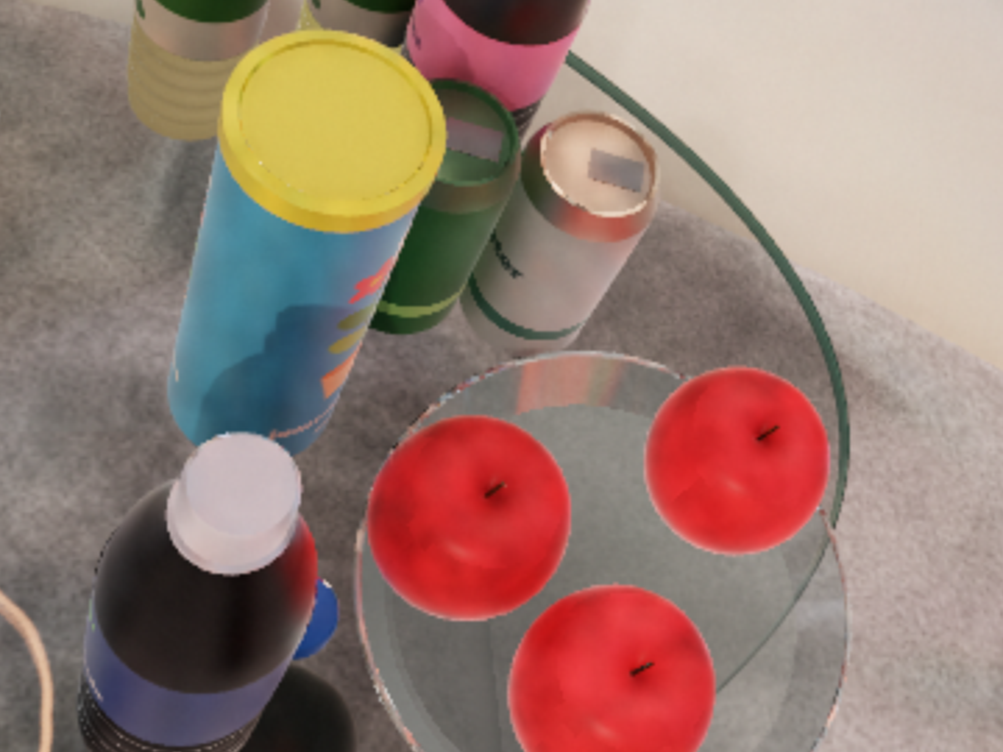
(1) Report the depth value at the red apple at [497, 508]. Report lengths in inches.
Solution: 23.1 in.
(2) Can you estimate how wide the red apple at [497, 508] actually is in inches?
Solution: 2.9 in.
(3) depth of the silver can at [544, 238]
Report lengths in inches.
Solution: 24.5 in.
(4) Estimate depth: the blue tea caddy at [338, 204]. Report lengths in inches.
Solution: 18.8 in.
